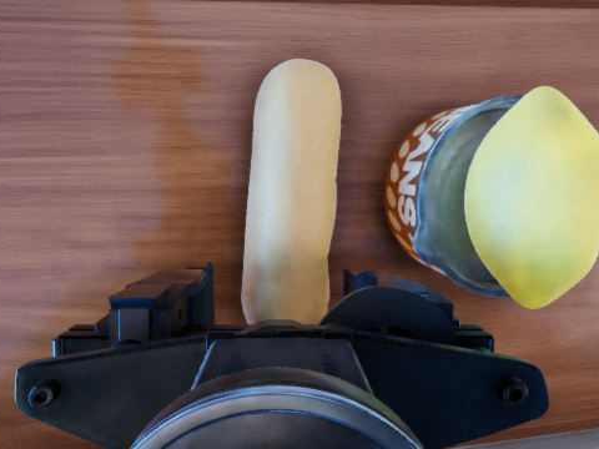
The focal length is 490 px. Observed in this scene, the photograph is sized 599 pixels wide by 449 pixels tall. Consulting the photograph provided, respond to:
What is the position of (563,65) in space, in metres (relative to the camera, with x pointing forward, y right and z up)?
(0.195, 0.103, 0.062)

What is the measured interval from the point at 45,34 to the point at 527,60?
0.174 meters

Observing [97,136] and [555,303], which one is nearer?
[97,136]

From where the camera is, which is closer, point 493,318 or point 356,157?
point 356,157

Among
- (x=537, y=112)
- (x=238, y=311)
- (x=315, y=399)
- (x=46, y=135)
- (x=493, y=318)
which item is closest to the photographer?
(x=315, y=399)

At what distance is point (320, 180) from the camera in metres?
0.150

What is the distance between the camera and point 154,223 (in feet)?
0.563

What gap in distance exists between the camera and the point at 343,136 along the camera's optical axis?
7.13 inches

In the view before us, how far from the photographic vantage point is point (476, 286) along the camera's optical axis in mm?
163

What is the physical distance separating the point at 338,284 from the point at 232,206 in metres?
0.051

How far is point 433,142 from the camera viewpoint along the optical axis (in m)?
0.159

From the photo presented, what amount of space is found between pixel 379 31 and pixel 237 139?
0.065 m

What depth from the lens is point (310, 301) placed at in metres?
0.157

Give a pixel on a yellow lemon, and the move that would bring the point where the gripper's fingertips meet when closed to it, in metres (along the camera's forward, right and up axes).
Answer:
(528, 237), offset (-0.025, 0.067, 0.022)

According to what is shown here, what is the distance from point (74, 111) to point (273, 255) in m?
0.083

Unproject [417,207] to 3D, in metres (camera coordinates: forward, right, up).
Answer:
(0.156, 0.037, 0.005)

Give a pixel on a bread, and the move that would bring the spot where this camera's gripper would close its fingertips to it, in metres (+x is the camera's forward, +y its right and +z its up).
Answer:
(285, 232), offset (-0.009, 0.001, 0.023)

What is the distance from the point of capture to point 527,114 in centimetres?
14.0

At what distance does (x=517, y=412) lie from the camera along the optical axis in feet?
0.313
